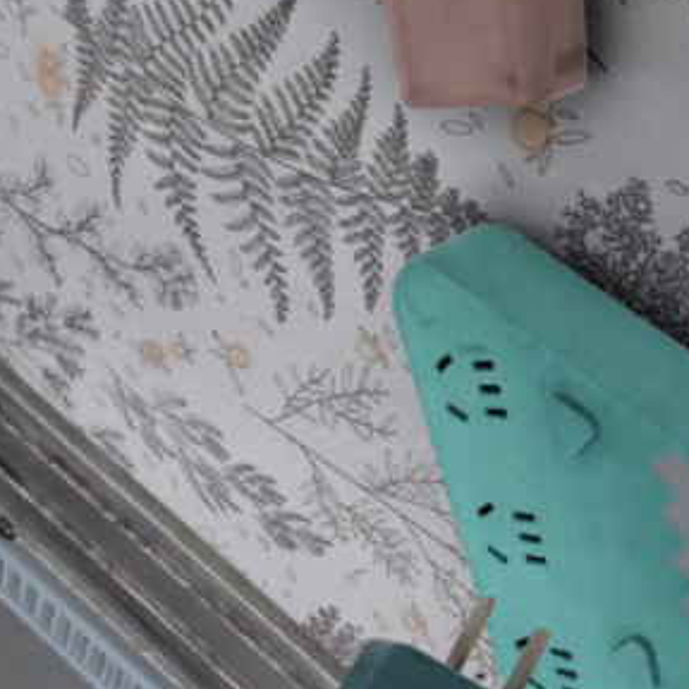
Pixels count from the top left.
For the point at (386, 601) versus the teal triangular power strip at (563, 513), closer to the camera is the teal triangular power strip at (563, 513).
Looking through the camera, the point at (572, 386) is about 10.0 in away.
The estimated distance from the teal triangular power strip at (563, 513) to the point at (450, 340) is 2.0 in.
